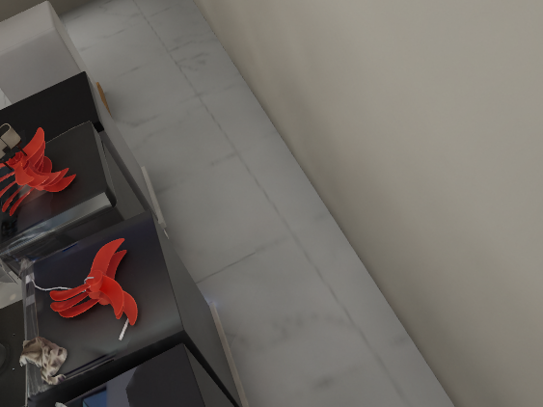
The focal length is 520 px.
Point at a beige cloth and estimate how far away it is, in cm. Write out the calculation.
Pixel: (40, 345)
Opposite edges: (42, 378), (44, 337)
Size in pixels = sqrt((44 - 42)**2 + (378 - 337)**2) = 41 px
Physical size ~ 14.5 cm
Depth = focal length * physical size / size in pixels = 520 * 14.5 / 41 = 183.9 cm
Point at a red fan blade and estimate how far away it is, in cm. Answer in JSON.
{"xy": [18, 163], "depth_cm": 214.9}
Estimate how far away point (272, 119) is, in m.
3.51
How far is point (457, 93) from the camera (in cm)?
103.5
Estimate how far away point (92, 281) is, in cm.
184.1
